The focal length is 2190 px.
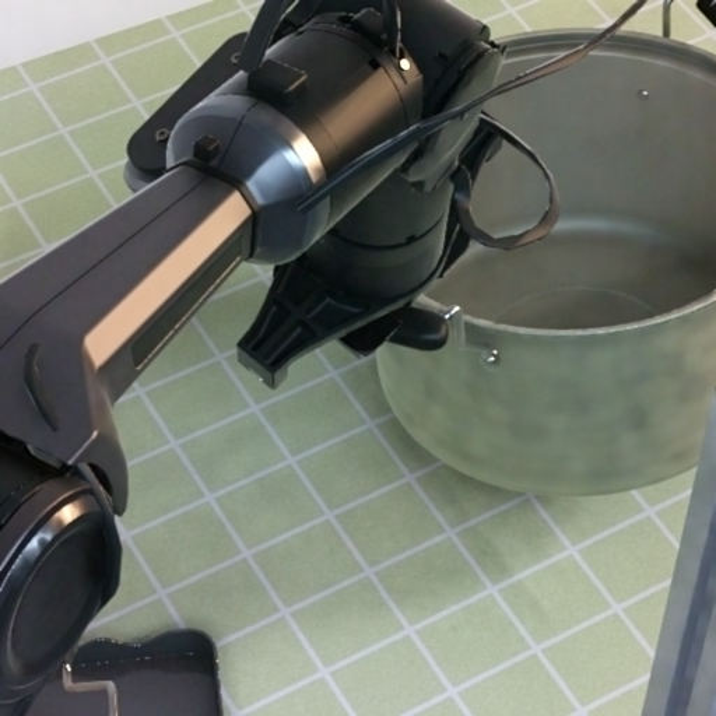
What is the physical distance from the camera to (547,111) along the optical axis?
1.146 meters

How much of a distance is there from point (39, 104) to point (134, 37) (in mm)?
79

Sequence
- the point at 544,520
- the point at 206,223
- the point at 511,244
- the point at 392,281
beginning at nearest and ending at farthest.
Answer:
the point at 206,223 < the point at 511,244 < the point at 392,281 < the point at 544,520

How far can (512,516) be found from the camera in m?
1.107

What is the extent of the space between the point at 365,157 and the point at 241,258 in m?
0.049

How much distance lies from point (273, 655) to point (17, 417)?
49.2 centimetres

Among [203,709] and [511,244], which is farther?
[203,709]

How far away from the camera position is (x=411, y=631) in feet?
3.487

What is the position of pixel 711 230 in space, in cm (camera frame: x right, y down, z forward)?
(18.7, -6.8, 115.8)

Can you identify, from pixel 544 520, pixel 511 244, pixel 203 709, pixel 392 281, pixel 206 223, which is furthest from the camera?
pixel 544 520

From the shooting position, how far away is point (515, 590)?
1.079 metres

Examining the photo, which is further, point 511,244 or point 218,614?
point 218,614

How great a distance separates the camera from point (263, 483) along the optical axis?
1118 millimetres

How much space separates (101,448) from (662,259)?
64.2 centimetres

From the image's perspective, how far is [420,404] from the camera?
1.063 metres

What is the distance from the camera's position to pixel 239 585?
107.8cm

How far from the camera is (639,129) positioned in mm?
1143

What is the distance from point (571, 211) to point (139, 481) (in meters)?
0.280

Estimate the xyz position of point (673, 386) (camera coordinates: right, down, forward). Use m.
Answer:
(0.146, 0.013, 1.012)

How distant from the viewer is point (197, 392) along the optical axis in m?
1.155

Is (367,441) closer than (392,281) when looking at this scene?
No

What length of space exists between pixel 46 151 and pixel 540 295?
30.7 centimetres

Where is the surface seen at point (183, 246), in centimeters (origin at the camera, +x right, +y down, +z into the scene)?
(-5.1, -3.2, 64.0)
